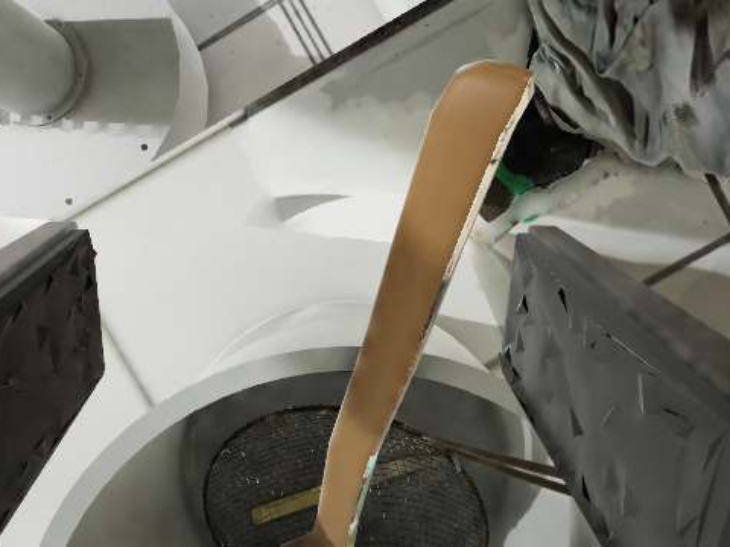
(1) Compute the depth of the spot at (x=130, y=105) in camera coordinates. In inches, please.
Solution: 43.1in
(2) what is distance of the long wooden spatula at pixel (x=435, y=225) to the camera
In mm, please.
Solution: 218mm
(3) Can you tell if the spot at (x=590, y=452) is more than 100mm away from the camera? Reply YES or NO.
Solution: NO
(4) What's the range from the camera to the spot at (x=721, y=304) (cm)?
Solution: 61.1cm
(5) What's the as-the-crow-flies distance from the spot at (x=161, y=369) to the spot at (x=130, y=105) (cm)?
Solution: 65.7cm
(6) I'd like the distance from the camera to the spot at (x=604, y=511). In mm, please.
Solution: 63mm
